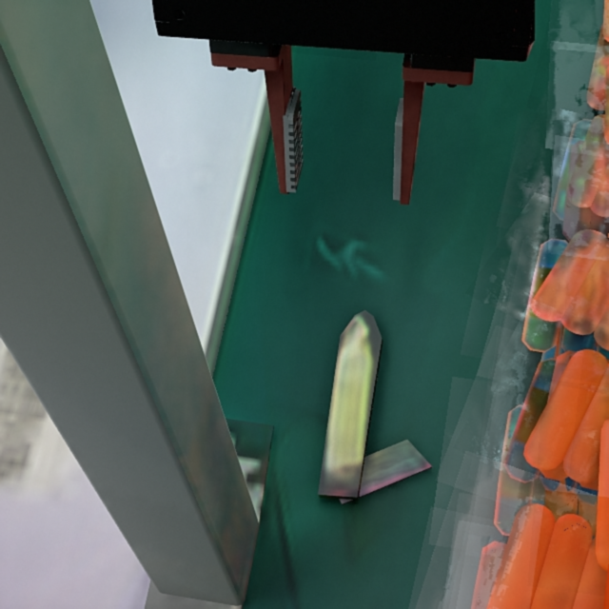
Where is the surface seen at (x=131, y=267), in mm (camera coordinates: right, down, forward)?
(-45, -9, 351)

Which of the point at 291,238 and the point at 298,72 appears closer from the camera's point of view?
the point at 291,238

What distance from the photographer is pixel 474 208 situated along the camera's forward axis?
26.75 inches

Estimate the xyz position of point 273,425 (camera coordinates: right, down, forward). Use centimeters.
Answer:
(-1.4, 5.7, 63.2)

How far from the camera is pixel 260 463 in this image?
0.623 m

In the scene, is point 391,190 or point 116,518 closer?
point 116,518

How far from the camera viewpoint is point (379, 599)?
1.945 feet

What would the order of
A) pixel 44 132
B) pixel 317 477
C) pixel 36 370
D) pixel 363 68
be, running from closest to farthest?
pixel 44 132, pixel 36 370, pixel 317 477, pixel 363 68

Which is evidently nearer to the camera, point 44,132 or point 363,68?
point 44,132

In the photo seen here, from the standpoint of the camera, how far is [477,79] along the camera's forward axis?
0.715 metres

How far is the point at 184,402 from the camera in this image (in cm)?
42.9

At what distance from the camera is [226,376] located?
0.648m

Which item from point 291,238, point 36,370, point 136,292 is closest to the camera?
point 136,292

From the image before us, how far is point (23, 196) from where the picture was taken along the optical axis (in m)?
0.297

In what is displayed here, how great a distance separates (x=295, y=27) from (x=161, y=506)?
0.596ft

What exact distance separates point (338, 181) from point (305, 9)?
8.05 inches

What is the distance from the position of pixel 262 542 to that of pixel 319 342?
102mm

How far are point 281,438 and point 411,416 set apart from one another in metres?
0.061

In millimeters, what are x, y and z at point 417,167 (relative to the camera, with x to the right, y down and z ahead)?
(58, -70, 693)

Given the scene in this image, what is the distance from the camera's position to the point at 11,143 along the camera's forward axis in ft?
0.911

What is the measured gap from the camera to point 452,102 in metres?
0.710

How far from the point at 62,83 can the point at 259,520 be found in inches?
14.22

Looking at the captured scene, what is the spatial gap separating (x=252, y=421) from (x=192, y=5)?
0.703 feet
